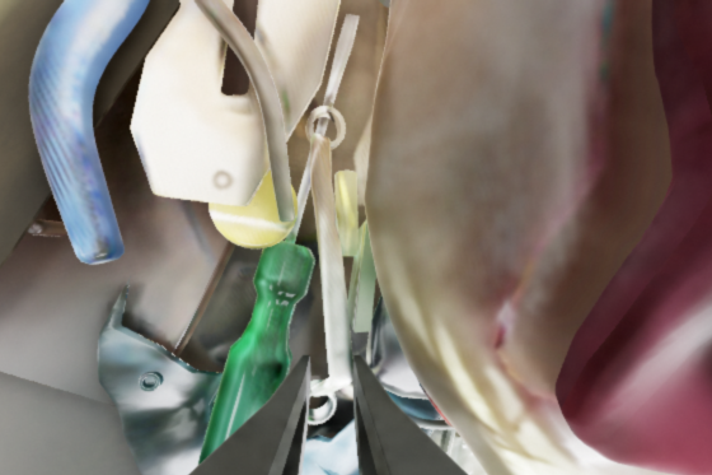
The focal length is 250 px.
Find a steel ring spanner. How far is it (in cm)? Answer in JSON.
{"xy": [323, 185], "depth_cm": 10.1}
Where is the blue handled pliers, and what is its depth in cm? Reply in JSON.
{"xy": [73, 186], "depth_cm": 7.3}
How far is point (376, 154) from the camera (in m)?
0.09
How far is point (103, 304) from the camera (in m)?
0.10
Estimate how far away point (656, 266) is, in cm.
3.4
